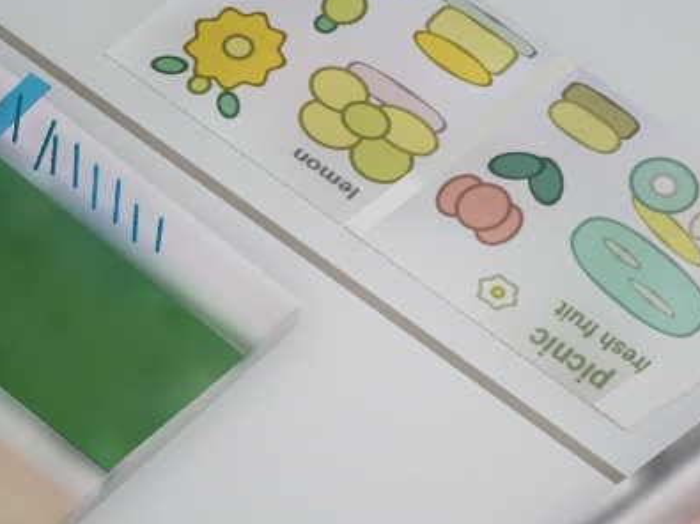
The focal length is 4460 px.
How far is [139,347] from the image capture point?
34.83 inches

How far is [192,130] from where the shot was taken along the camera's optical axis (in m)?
0.93

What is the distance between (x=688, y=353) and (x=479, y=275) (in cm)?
4.6

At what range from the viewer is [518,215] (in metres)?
0.92

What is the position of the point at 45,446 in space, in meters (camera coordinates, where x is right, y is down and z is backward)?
(-0.059, 0.036, -0.869)

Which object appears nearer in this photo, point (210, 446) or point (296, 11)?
point (210, 446)

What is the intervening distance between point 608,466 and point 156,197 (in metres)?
0.11

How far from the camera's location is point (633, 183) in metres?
0.93

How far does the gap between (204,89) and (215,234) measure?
0.04 metres

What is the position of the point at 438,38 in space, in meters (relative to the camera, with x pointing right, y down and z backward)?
(0.019, -0.048, -0.947)

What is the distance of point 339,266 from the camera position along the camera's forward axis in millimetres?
913

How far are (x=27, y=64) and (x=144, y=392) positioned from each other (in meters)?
0.09

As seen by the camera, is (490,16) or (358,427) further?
(490,16)

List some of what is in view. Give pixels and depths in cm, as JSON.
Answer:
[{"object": "cartoon sticker sheet", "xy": [388, 144], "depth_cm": 92.9}]

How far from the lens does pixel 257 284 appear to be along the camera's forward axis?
89.7 centimetres

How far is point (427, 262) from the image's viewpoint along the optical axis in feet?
3.00

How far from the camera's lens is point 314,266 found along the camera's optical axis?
0.91 m
